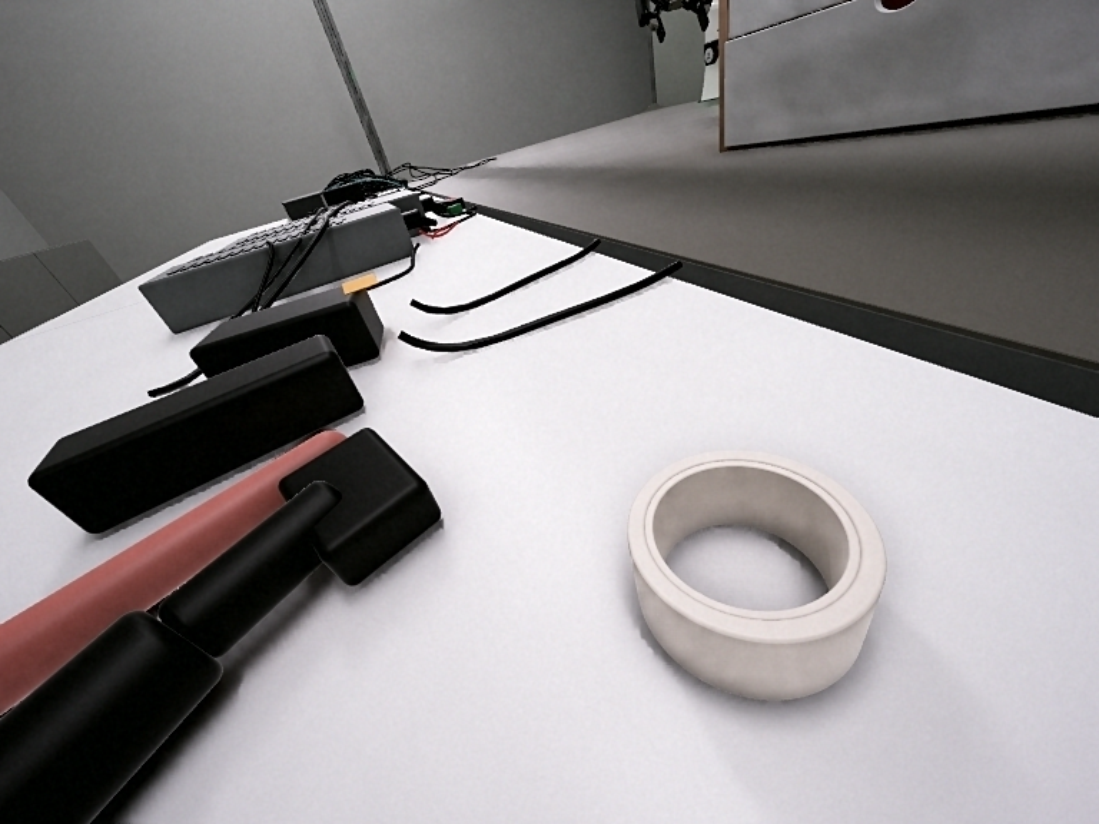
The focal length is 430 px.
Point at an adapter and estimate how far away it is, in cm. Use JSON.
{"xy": [139, 442], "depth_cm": 15.2}
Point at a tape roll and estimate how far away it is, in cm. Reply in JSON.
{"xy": [794, 657], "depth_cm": 6.3}
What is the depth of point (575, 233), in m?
0.372
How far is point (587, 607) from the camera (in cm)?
9.4
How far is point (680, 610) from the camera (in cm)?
6.8
